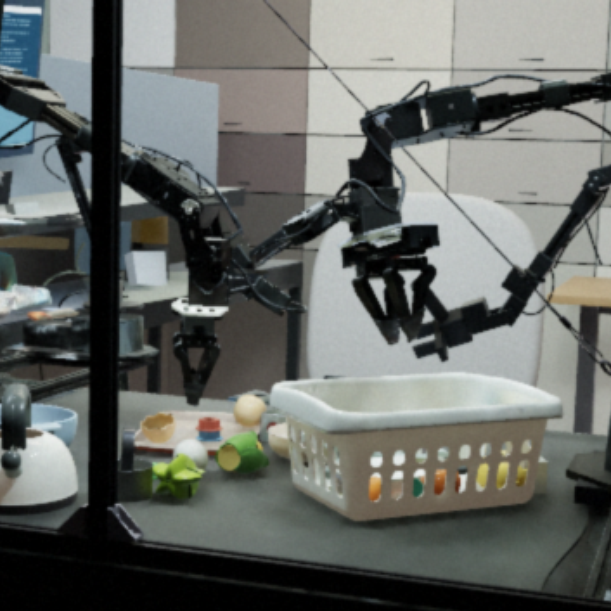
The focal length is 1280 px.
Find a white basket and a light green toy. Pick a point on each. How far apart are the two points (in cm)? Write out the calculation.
White basket: at (329, 414), depth ~ 124.4 cm
Light green toy: at (179, 482), depth ~ 131.8 cm
Offset in the image plane ~ 17.2 cm
Depth offset = 131.8 - 124.4 = 7.4 cm
Total distance = sqrt(offset in the image plane**2 + depth offset**2) = sqrt(17.2**2 + 7.4**2) = 18.7 cm
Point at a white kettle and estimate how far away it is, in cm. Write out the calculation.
Location: (4, 463)
Opposite edges: (16, 384), (16, 515)
Apparent span = 515 - 384 = 131 px
True span ~ 13.1 cm
Distance from the camera = focal length * true span / apparent span = 1280 * 13.1 / 131 = 128.0 cm
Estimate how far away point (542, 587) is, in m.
1.091
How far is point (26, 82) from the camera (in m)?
1.593
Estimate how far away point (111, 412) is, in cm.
112.0
